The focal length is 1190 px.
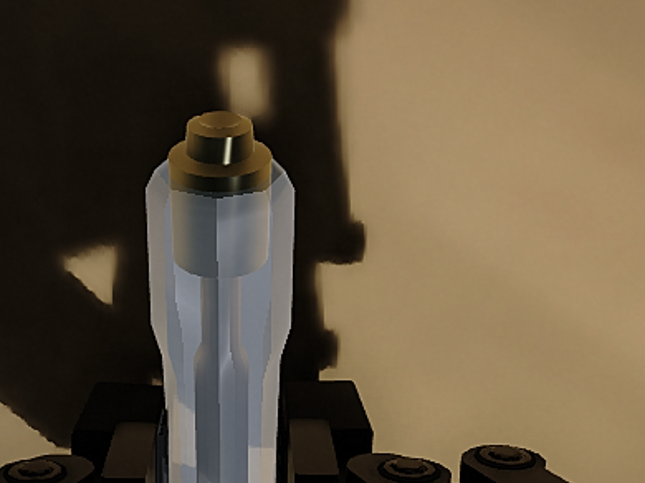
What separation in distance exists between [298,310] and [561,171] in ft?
0.106

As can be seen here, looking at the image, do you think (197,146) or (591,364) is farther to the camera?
(591,364)

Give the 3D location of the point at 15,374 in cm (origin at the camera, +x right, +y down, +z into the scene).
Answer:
(-3.6, 1.5, 13.6)

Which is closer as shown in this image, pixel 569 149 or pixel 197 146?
pixel 197 146

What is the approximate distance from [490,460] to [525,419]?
36mm

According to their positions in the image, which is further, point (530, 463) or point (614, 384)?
point (614, 384)

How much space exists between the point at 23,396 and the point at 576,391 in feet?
0.212

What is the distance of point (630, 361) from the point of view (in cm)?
13.9

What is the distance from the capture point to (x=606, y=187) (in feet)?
0.423

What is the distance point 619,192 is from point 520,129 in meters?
0.013

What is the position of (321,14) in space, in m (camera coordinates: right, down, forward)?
(0.000, -0.022, 0.119)

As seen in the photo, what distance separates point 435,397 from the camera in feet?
0.459

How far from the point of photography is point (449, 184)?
0.128 metres

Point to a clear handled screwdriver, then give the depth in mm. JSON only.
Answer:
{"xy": [202, 282], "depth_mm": 108}

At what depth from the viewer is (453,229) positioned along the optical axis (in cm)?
13.0

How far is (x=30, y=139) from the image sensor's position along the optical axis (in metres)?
0.123

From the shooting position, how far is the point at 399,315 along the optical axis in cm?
13.5

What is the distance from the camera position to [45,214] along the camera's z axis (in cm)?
12.7
